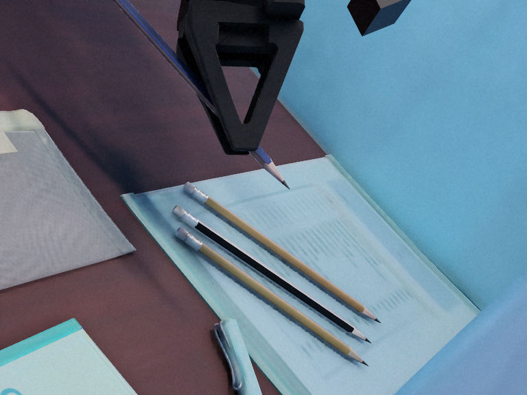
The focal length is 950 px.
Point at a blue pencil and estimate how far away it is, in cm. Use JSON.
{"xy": [132, 13], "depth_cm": 55.5}
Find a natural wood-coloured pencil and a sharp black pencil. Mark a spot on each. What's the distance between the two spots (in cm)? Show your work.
Natural wood-coloured pencil: at (190, 189), depth ~ 67.2 cm
Sharp black pencil: at (185, 217), depth ~ 64.2 cm
Gap across the image ~ 1.9 cm
Depth gap = 67.2 - 64.2 = 3.0 cm
Total distance = sqrt(gap across the image**2 + depth gap**2) = sqrt(1.9**2 + 3.0**2) = 3.6 cm
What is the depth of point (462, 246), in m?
0.861
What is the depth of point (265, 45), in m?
0.549
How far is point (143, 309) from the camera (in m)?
0.553
